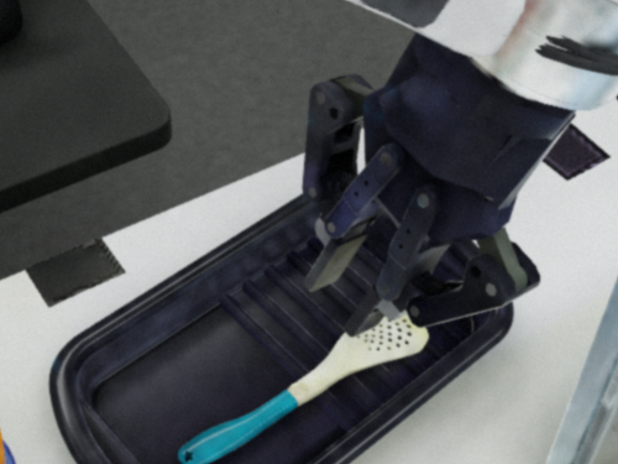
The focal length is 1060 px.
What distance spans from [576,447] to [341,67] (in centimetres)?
155.4

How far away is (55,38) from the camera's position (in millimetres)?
763

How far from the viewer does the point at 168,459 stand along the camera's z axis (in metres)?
0.558

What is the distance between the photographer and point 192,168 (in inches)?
70.54

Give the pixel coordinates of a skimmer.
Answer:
(349, 355)

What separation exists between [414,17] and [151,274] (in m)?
0.319

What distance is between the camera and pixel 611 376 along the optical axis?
1.409ft

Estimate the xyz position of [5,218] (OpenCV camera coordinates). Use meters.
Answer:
(-0.488, -0.022, 1.710)

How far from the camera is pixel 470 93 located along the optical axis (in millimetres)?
394

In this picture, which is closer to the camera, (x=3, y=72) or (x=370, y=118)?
(x=370, y=118)

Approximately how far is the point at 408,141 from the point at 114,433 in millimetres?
249

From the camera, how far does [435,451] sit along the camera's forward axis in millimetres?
567

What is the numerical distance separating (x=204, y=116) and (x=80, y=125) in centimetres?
117.7

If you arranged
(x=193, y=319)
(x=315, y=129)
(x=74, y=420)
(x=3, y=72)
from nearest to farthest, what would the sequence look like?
(x=315, y=129)
(x=74, y=420)
(x=193, y=319)
(x=3, y=72)

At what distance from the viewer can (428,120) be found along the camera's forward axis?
1.353ft

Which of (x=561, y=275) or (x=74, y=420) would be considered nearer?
(x=74, y=420)

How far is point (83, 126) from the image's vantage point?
707mm

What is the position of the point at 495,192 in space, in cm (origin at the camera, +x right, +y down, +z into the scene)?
(7.6, -1.6, 42.9)
